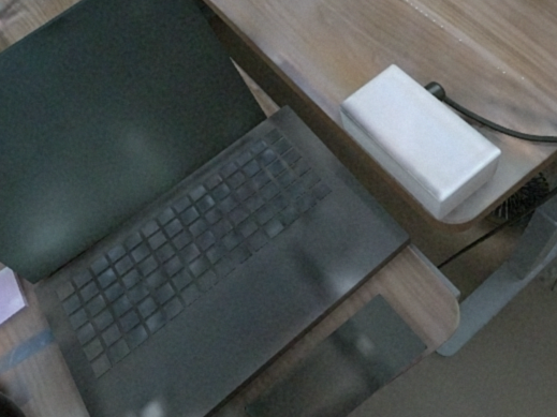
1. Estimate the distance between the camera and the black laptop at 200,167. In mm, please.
554
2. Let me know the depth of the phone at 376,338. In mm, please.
442
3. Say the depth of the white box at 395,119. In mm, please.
443
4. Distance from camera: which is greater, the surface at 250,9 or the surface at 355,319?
surface at 250,9
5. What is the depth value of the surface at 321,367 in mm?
444
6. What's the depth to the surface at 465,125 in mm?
423
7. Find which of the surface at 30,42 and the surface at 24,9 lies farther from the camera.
surface at 24,9
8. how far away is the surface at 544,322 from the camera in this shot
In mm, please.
1168
